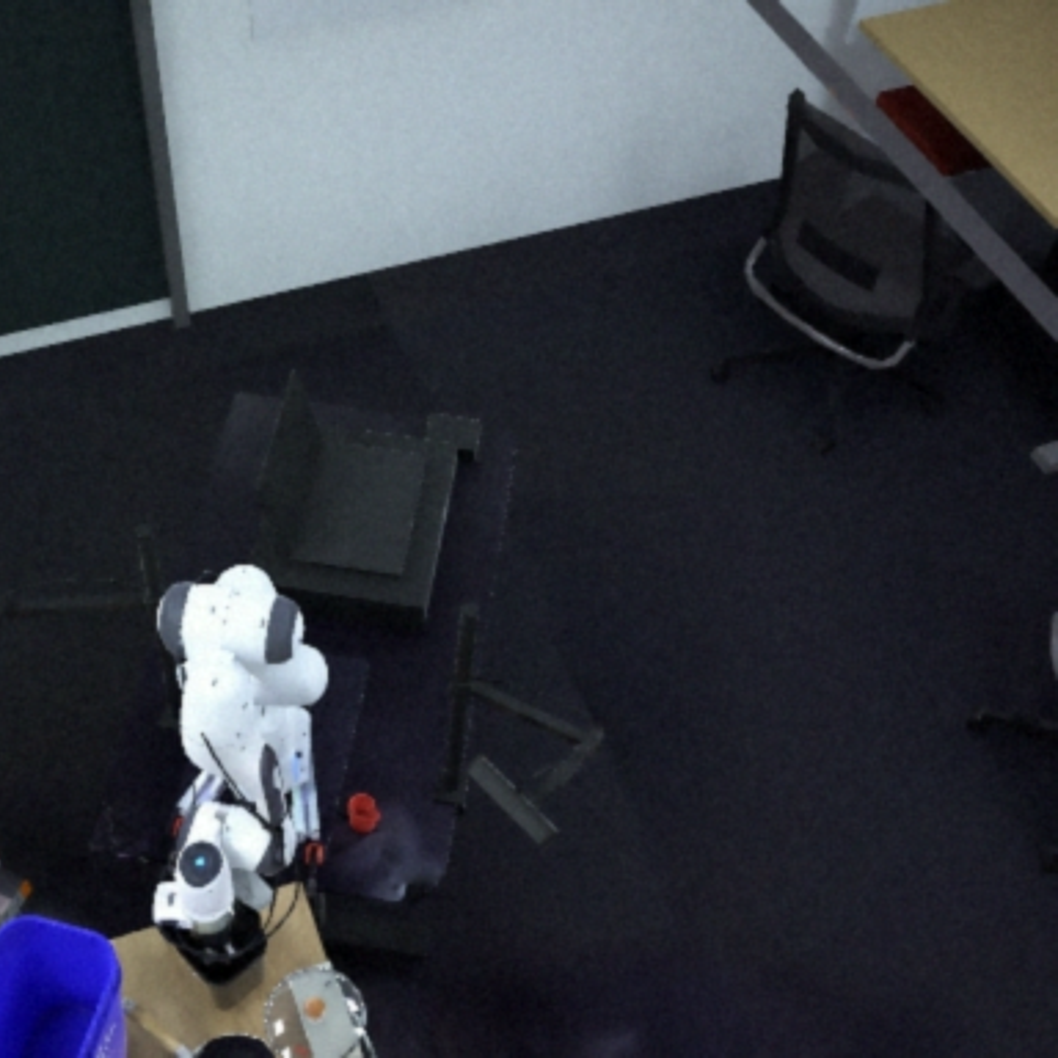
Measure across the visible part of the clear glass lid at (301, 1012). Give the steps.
Physical span ≈ 17.1 cm
Edges: (264, 1012), (366, 1012)
Span in pixels = 366 - 264 = 102 px
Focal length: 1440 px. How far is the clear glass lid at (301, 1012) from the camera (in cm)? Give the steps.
Depth = focal length × physical span / span in pixels = 1440 × 17.1 / 102 = 241.4 cm
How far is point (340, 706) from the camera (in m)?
2.89
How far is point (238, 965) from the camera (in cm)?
253.7
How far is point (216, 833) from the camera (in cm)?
227.8
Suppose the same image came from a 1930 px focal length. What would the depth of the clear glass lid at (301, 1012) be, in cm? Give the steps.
Depth = focal length × physical span / span in pixels = 1930 × 17.1 / 102 = 323.6 cm
